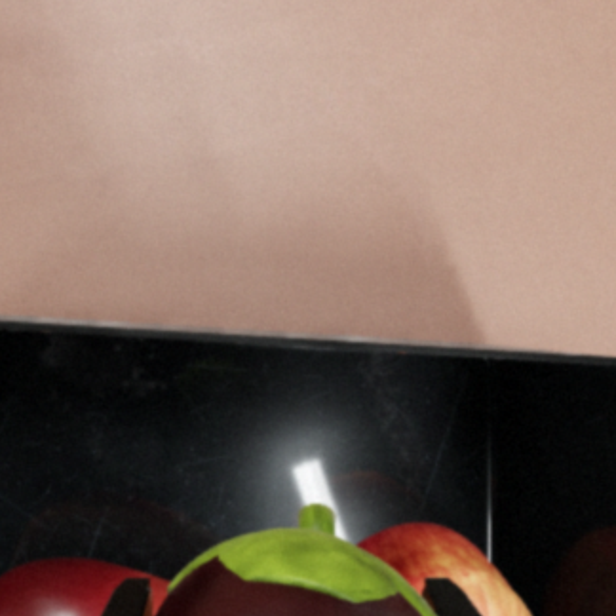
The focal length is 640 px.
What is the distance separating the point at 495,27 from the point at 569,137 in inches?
2.51

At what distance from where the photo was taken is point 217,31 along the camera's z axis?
0.894 feet

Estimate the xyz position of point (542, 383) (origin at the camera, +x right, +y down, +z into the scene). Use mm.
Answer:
(89, 26, 263)

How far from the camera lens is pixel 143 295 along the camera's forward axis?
27.0cm

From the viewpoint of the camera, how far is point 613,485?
0.227 meters

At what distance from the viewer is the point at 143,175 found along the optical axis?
0.268 m

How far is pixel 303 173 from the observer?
11.12 inches

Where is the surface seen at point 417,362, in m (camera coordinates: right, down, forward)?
(0.046, 0.021, 0.290)

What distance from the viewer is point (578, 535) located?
9.64 inches

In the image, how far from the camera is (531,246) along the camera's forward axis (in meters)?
0.305

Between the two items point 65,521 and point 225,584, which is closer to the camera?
point 225,584

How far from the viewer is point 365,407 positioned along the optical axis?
28.6cm

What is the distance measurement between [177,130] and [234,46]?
48 millimetres

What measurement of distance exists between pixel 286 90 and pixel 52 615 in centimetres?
21.7

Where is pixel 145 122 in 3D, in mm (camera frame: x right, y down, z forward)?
(-72, -82, 268)

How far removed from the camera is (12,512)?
0.259 meters

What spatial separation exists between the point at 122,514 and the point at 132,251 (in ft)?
0.344

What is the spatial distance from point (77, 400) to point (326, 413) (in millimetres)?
103

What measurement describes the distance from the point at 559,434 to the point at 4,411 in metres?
0.212
